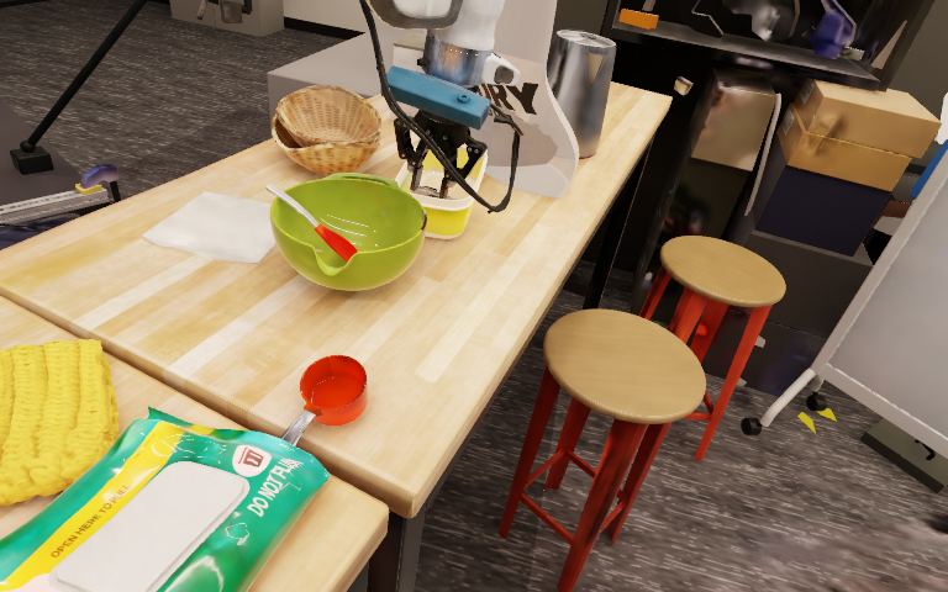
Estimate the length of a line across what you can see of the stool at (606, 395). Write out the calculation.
Physical size ≈ 55.0 cm
Edge pixels: (534, 513), (651, 322)
Size in pixels = √((651 - 534)² + (513 - 322)²) = 224 px
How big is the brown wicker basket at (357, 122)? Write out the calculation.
Physical size ≈ 16.5 cm
Edge pixels: (279, 118), (377, 111)
Size in pixels = √((377 - 279)² + (118 - 111)²) = 98 px
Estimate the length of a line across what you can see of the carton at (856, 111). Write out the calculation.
Physical size ≈ 43.8 cm
Edge pixels: (796, 97), (937, 131)
Size in pixels = √((937 - 796)² + (131 - 97)²) = 145 px
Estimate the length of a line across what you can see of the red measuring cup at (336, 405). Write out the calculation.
Physical size ≈ 5.7 cm
Edge pixels: (301, 394), (360, 414)
Size in pixels = √((360 - 301)² + (414 - 394)²) = 62 px
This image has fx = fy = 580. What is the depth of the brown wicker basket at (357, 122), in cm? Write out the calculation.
Distance from the camera = focal length × physical size / size in pixels = 580 × 16.5 / 98 = 97.7 cm
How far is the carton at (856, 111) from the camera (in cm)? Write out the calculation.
Distance from the camera = focal length × physical size / size in pixels = 580 × 43.8 / 145 = 175.2 cm
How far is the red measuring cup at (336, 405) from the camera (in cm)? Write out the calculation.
Distance from the camera = focal length × physical size / size in pixels = 580 × 5.7 / 62 = 53.3 cm
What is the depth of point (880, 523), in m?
1.75
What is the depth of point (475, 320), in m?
0.70
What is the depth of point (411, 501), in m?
0.50
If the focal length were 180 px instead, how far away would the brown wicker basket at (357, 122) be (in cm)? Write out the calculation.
Distance from the camera = focal length × physical size / size in pixels = 180 × 16.5 / 98 = 30.3 cm
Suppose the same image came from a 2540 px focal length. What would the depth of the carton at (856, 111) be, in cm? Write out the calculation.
Distance from the camera = focal length × physical size / size in pixels = 2540 × 43.8 / 145 = 767.3 cm
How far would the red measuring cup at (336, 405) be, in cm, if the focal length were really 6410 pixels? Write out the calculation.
Distance from the camera = focal length × physical size / size in pixels = 6410 × 5.7 / 62 = 589.3 cm
